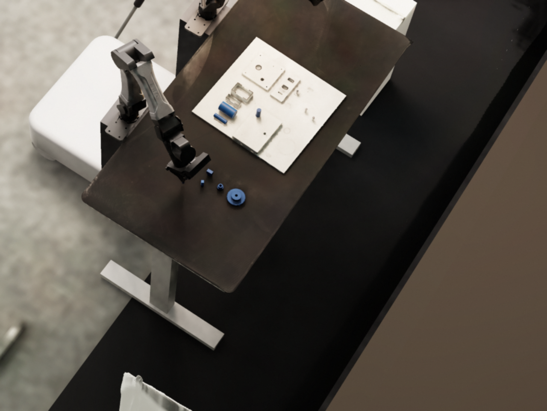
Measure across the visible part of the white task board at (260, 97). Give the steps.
Real span ≈ 38.3 cm
Endpoints: (224, 73), (314, 134)
Span in pixels = √((314 - 224)² + (134 - 73)²) = 109 px
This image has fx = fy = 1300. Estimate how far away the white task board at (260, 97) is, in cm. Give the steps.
Distance = focal length · real span / span in pixels = 1300 · 38.3 / 109 = 456.8 cm
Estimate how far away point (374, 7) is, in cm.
493.7
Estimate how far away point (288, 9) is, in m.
4.668
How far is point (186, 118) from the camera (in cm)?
443.1
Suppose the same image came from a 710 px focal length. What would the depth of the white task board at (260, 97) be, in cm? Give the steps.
Distance = focal length · real span / span in pixels = 710 · 38.3 / 109 = 249.5 cm
